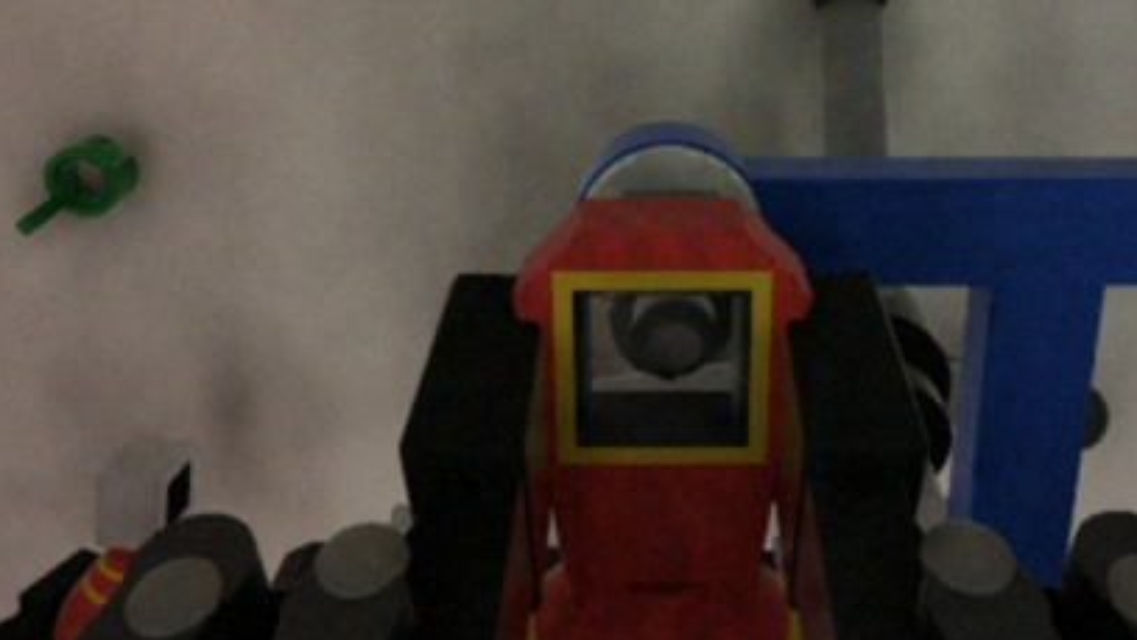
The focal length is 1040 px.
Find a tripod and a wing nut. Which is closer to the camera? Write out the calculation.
Tripod: at (850, 32), depth ≈ 22.6 cm
Wing nut: at (74, 191), depth ≈ 25.8 cm
Compare the depths: 22.6 < 25.8
Closer to the camera: tripod
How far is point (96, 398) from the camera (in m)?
0.286
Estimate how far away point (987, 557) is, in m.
0.059
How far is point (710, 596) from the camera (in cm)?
8.3
